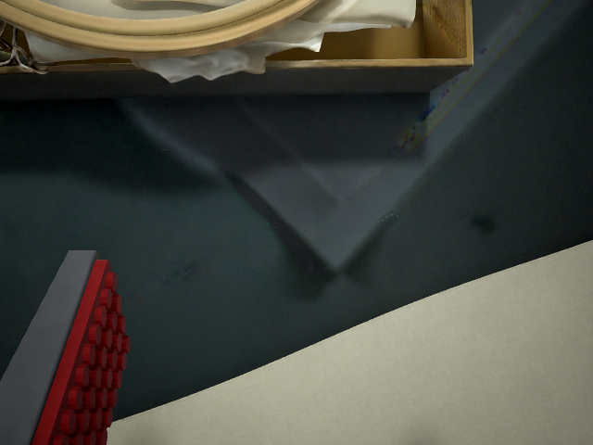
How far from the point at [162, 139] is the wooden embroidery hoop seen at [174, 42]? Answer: ~7.3cm
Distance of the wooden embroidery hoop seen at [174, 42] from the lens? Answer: About 17.2cm from the camera.
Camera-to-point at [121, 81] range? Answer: Its depth is about 20.6cm.
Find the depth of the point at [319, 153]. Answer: Estimated at 24.5cm.
